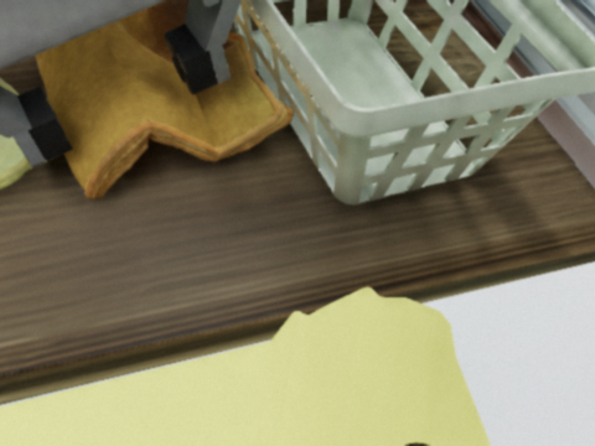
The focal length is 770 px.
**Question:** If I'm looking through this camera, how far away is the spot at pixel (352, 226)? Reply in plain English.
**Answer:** The spot at pixel (352, 226) is at a depth of 277 mm.

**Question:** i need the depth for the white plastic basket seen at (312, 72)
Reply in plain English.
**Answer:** The camera is separated from the white plastic basket seen at (312, 72) by 231 mm.

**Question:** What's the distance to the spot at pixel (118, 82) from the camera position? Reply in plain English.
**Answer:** From where the picture was taken, the spot at pixel (118, 82) is about 264 mm away.

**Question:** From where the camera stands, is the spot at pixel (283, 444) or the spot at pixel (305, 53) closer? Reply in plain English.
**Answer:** For the spot at pixel (283, 444) versus the spot at pixel (305, 53), closer to the camera is the spot at pixel (283, 444).

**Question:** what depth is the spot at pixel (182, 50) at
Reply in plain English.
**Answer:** Measured from the camera, the spot at pixel (182, 50) is 259 mm away.

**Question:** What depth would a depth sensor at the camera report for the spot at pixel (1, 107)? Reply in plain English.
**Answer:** The depth of the spot at pixel (1, 107) is 239 mm.

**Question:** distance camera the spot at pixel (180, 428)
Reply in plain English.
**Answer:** The depth of the spot at pixel (180, 428) is 105 mm.

